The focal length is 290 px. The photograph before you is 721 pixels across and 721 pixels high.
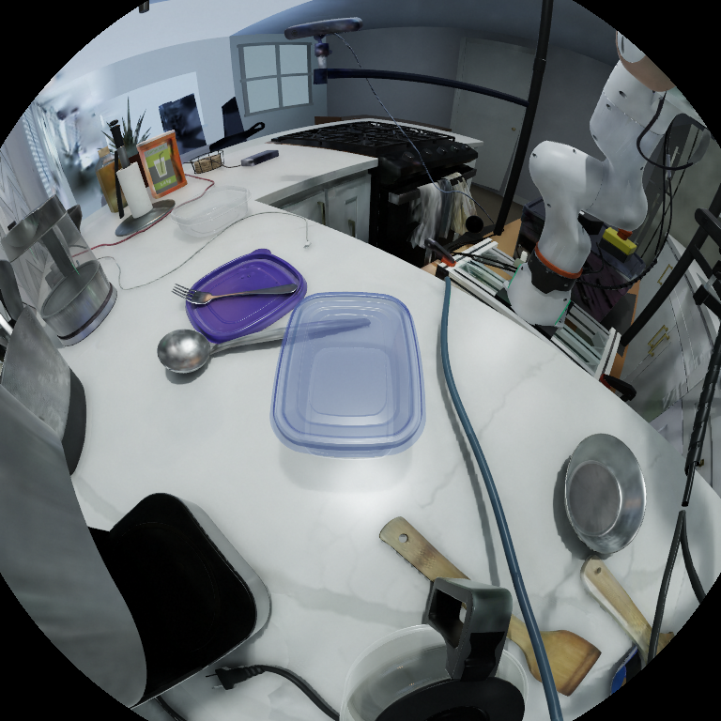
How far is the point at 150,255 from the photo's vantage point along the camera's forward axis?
473mm

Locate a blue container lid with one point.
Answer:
[333,405]

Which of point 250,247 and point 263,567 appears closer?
point 263,567

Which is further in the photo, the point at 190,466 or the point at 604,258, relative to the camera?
the point at 604,258

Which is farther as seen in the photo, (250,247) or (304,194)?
(304,194)

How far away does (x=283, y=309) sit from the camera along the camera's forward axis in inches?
14.01

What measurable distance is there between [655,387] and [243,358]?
4.791 feet

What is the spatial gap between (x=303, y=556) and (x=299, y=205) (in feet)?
2.737

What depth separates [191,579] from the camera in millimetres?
143

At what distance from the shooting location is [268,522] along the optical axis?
0.707 feet

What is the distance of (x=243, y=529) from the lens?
209mm

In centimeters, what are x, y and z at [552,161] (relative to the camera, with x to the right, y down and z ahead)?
(32.2, -33.5, 32.5)

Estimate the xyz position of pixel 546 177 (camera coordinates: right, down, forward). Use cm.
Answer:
(32.1, -31.5, 35.3)

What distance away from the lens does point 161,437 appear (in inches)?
10.03

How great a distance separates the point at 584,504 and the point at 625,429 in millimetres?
140

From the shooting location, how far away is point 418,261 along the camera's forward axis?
1.437 metres

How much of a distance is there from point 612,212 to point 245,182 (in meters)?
0.913

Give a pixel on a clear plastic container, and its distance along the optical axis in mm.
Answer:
(189, 213), 536 mm

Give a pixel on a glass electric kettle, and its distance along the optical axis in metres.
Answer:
(65, 299), 0.277 metres

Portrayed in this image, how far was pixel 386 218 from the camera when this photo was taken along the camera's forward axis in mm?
1005

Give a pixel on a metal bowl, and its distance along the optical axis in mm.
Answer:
[603,504], 208 mm
